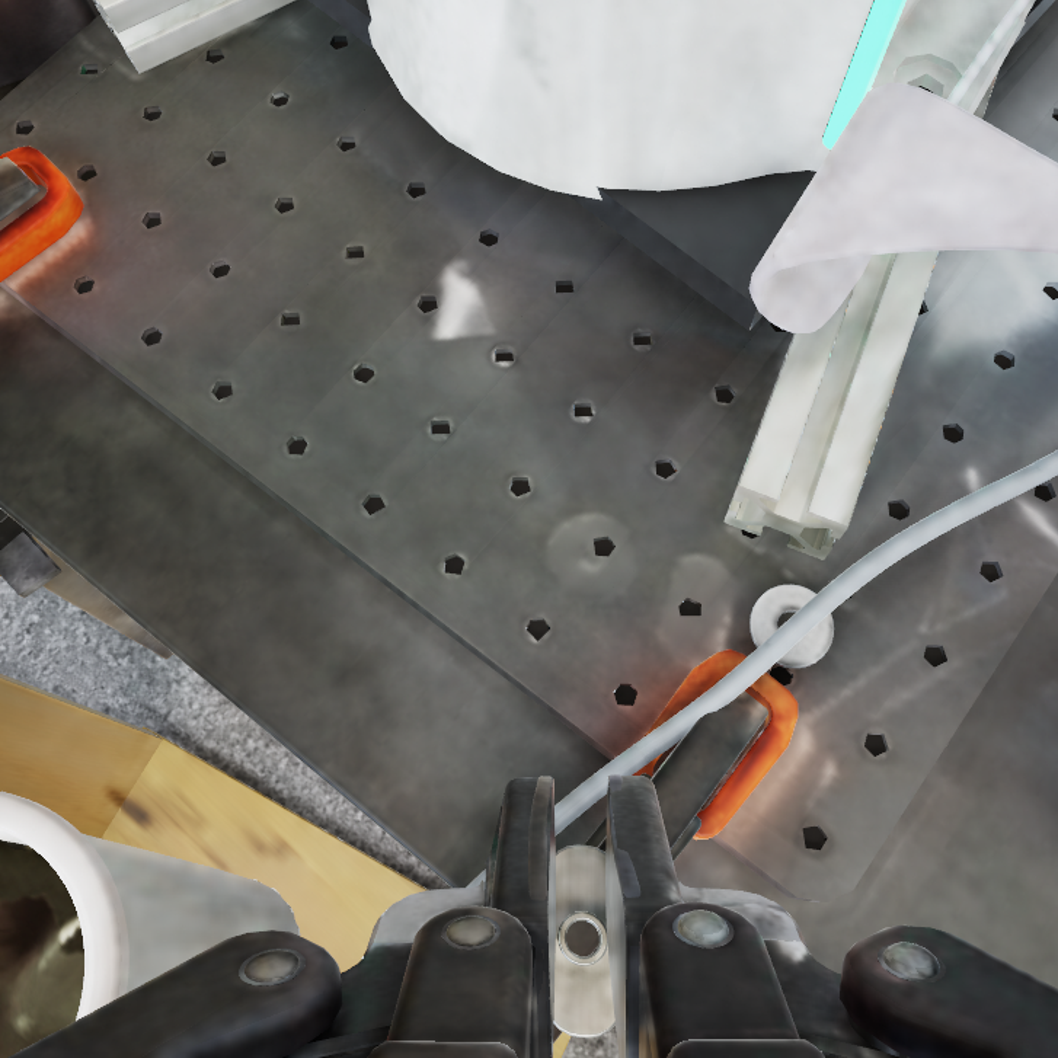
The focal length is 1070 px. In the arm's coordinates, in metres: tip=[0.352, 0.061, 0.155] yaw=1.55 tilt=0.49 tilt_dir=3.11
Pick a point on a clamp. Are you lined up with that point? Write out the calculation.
Clamp: pixel (42, 217)
Spot straight below the gripper: (571, 856)
Offset right in the image ≈ -0.135 m
Offset up in the image ≈ 0.156 m
Image right, in the arm's axes = (cos(yaw), sin(yaw)) = (cos(1.55), sin(1.55)) = (0.021, 1.000)
Image up, in the arm's axes = (-sin(yaw), cos(yaw)) = (-1.000, 0.021)
Move = offset right × image right + offset up × image up = -0.135 × (0.021, 1.000) + 0.156 × (-1.000, 0.021) = (-0.159, -0.132) m
New position = tip + move = (0.352, 0.061) + (-0.159, -0.132) = (0.193, -0.071) m
Length of the move = √((-0.159)² + (-0.132)²) = 0.207 m
Lined up (within 0.02 m)? 0.207 ≥ 0.02, so no
